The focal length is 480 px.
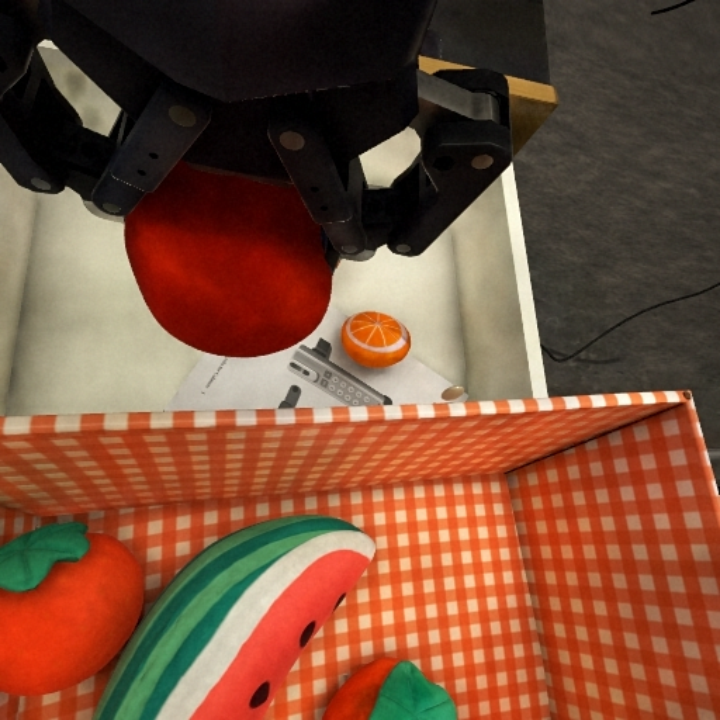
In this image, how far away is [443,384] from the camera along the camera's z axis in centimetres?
42.8

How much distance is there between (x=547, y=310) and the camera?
4.656ft

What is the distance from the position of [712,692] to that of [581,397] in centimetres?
11.2

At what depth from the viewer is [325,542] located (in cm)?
18.1

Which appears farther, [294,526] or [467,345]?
[467,345]

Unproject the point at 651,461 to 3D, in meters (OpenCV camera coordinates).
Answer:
(0.112, 0.039, 0.184)

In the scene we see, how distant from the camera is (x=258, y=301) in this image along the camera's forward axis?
6.33 inches

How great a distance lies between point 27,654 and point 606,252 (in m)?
1.728

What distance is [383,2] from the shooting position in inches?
2.97

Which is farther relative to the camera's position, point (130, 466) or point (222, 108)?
point (130, 466)

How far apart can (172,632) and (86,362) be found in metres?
0.271

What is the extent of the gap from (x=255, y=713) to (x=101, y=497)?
91 millimetres

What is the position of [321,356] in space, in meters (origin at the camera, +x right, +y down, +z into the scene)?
(-0.033, -0.003, 0.409)

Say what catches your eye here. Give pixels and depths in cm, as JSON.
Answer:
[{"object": "watermelon slice plush", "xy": [246, 608], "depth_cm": 15.3}, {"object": "orange half plush toy", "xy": [362, 331], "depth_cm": 38.3}]

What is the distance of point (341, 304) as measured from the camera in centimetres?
43.4

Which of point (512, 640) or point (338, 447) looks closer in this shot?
point (338, 447)

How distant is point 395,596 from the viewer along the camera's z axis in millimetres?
214

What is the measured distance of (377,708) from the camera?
17.0cm
